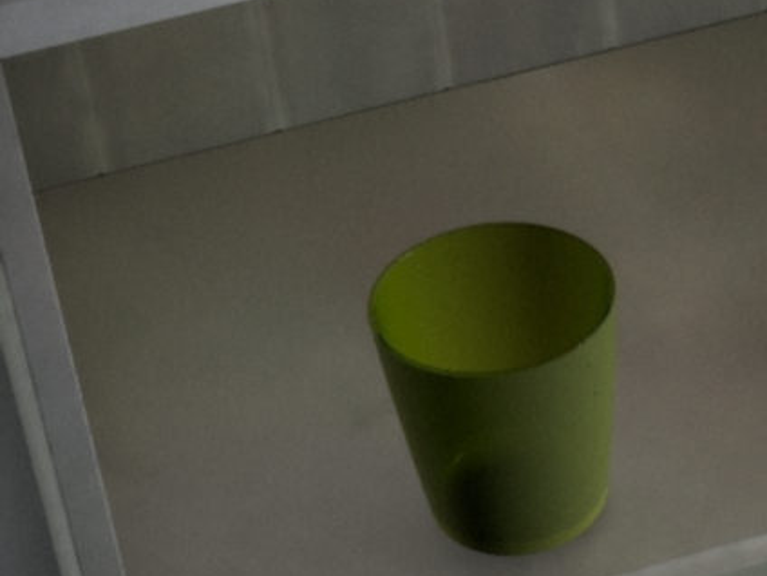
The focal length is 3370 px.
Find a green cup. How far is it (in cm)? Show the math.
Position in the image: (534, 334)
Edge pixels: (492, 222), (492, 554)
Span in pixels = 554 − 222 = 332 px
Physical span ≈ 10.4 cm
Distance = focal length × physical span / span in pixels = 3370 × 10.4 / 332 = 105.6 cm
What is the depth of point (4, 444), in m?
1.337
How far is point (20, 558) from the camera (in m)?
1.374
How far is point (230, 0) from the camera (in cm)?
88.0
